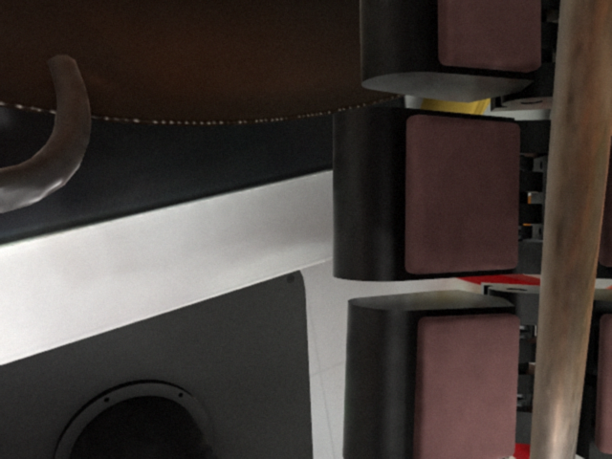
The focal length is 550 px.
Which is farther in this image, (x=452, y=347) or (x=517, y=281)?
(x=517, y=281)

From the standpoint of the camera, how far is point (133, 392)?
710mm

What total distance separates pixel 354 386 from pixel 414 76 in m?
0.049

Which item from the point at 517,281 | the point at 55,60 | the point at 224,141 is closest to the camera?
the point at 55,60

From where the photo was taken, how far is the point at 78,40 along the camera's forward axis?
5.61 inches

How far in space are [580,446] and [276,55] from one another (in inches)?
4.97

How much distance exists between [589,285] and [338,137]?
0.047 m

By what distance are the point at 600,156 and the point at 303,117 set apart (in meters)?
0.078

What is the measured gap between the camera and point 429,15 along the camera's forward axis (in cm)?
7.9

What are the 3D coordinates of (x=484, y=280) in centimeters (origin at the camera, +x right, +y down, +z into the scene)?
(42.7, 12.3, 132.6)

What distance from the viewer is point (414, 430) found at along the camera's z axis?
0.086m

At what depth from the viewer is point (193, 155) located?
0.308 m

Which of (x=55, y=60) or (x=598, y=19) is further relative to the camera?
(x=55, y=60)

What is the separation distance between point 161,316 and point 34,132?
48.5 centimetres

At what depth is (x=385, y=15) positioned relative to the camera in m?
0.080

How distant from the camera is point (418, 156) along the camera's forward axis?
8.1 cm

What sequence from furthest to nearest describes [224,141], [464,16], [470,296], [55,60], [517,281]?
[517,281] → [224,141] → [55,60] → [470,296] → [464,16]

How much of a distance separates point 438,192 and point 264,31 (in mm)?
111

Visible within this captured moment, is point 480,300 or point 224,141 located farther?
point 224,141

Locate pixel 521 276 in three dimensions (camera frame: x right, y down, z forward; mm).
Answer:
(484, 106, 1242)

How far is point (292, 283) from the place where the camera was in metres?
0.807

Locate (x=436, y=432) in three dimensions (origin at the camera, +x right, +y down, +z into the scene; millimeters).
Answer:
(20, 31, 85)

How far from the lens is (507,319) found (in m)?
0.090
